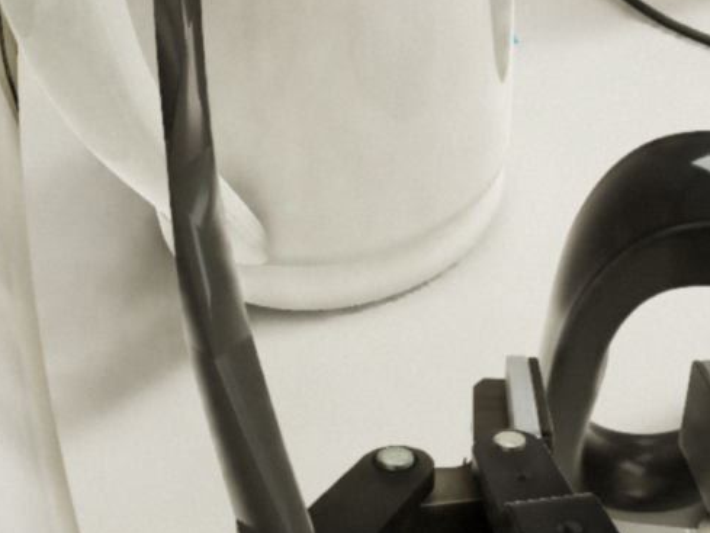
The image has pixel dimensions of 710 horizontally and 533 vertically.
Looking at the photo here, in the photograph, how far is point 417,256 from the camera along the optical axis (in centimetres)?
29.6

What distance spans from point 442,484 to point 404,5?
14.9 centimetres

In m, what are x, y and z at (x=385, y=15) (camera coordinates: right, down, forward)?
(0.007, -0.073, 0.216)

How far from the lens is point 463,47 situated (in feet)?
0.787

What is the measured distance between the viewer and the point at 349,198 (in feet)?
0.853

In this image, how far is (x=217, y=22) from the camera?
0.705 ft

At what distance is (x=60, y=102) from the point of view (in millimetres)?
186

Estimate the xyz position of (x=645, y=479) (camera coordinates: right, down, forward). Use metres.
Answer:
(0.082, 0.061, 0.202)

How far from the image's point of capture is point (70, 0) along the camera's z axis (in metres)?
0.156

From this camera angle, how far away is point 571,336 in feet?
0.477

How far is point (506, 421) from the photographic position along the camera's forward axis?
13.7cm

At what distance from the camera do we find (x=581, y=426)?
0.170 meters

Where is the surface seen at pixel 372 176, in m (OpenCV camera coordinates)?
(0.005, -0.030, 0.255)
